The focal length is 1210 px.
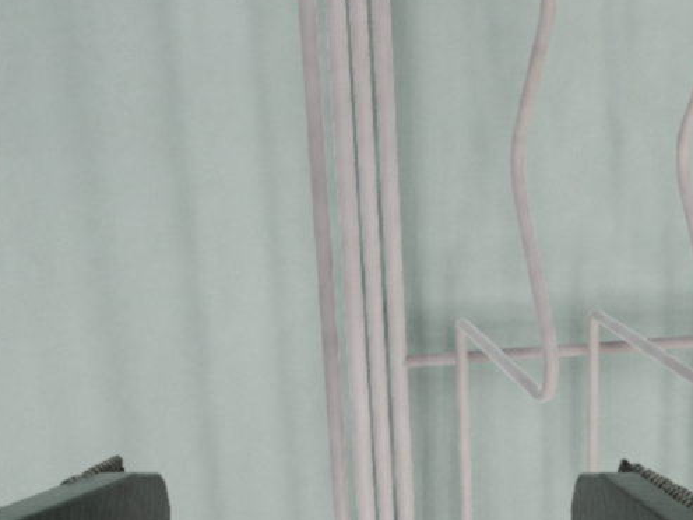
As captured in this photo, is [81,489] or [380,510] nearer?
[81,489]

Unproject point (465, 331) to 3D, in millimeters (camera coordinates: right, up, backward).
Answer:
(26, -16, -263)

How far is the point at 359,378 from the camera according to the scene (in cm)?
20.6

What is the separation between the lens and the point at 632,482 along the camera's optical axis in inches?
4.86

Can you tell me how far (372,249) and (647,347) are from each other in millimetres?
59

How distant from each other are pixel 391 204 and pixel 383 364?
0.040 metres

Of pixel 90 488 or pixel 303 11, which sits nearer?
pixel 90 488

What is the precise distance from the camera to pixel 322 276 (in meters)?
0.163

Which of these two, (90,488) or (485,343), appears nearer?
(90,488)

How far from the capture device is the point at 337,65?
0.620ft

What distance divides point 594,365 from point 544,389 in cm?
6.6

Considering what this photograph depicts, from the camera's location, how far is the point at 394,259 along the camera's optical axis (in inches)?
10.54

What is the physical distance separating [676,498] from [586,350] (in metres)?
0.166

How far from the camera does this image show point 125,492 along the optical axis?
0.127 metres

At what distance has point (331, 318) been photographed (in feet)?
0.542

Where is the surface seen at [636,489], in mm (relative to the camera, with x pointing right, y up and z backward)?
(29, -23, -119)

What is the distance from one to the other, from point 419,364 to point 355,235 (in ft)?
0.276

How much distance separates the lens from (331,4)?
186 mm

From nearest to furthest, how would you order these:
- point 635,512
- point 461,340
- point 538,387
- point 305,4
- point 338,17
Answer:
point 635,512
point 305,4
point 338,17
point 538,387
point 461,340

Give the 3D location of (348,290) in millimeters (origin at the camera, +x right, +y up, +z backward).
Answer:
(0, -5, -201)

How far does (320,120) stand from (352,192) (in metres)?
0.040

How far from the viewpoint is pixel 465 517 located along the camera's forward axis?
0.286 m

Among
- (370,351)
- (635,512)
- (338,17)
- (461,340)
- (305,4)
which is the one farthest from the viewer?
(461,340)
